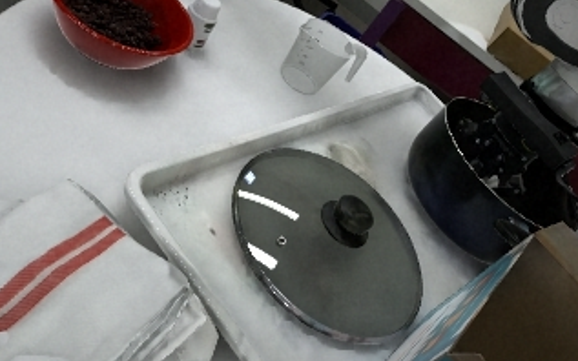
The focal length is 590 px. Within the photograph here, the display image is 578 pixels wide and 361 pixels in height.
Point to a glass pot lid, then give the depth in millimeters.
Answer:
[358, 256], 628 millimeters

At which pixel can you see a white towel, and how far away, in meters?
(97,303), 0.426 meters

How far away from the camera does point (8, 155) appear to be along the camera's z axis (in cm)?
52.0

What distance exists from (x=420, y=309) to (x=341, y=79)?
0.402 metres

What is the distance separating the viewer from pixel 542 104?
692mm

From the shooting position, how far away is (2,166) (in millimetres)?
511

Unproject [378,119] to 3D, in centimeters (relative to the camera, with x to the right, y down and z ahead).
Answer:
(13.9, -9.5, 90.1)

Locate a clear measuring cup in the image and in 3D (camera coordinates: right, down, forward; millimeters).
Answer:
[325, 57], at (50, -167, 781)

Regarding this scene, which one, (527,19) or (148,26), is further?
(148,26)

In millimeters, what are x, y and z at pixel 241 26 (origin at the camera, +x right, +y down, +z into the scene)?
(-70, -231, 866)

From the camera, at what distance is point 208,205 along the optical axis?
0.601m

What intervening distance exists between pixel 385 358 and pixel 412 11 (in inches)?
42.44

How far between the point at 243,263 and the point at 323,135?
268mm

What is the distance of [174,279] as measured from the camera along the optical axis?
45.2 centimetres

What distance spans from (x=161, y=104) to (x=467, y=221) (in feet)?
1.322

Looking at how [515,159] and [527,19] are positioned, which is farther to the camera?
[515,159]

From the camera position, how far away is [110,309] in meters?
0.429

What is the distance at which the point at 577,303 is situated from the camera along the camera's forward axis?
57.3 cm

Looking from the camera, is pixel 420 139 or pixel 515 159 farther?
pixel 420 139

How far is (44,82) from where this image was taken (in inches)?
23.30
